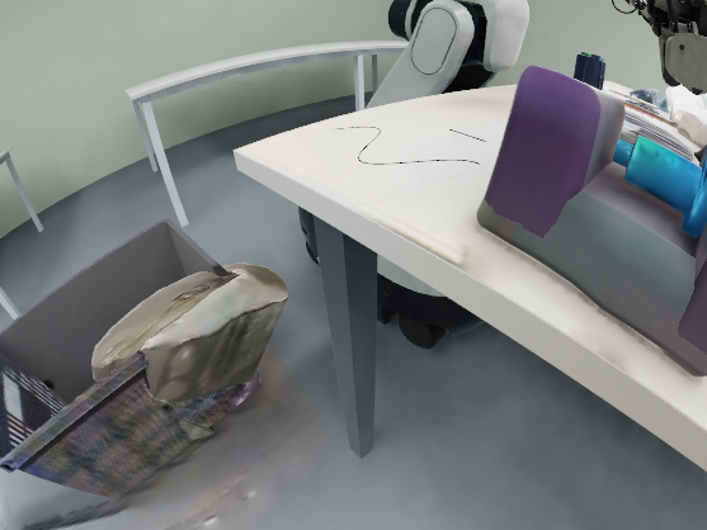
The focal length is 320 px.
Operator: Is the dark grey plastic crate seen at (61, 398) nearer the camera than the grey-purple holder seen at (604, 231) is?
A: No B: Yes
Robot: A: No
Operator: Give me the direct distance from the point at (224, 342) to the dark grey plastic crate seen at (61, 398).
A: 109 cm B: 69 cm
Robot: B: 69 cm
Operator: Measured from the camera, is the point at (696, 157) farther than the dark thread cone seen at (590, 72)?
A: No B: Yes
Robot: A: No
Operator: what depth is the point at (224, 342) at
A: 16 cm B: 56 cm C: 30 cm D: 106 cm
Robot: B: 56 cm
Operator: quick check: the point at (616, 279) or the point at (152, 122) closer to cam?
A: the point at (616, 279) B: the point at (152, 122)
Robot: A: the point at (616, 279)
